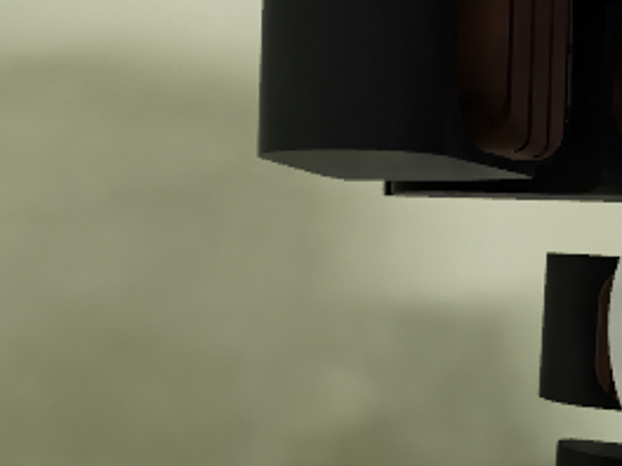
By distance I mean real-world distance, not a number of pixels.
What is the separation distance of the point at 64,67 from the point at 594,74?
4.05 inches

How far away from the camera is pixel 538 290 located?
172 millimetres

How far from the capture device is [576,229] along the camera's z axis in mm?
183

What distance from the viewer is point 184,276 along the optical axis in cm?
13.9

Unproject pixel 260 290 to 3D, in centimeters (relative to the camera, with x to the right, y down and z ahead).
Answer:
(-0.9, 1.0, 14.5)

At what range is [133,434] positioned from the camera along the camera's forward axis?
12.5cm

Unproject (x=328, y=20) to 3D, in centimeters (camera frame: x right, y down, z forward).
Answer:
(0.1, -1.1, 4.5)

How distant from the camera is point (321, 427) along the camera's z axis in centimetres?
14.0

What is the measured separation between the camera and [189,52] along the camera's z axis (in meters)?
0.158

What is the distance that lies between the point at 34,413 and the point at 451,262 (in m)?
0.083

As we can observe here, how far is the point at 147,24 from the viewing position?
0.514 ft

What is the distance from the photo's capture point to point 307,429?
0.454 feet

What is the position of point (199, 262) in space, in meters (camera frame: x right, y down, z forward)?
(-0.019, 0.005, 0.142)

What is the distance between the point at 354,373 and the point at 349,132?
106 millimetres

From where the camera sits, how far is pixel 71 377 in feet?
0.409
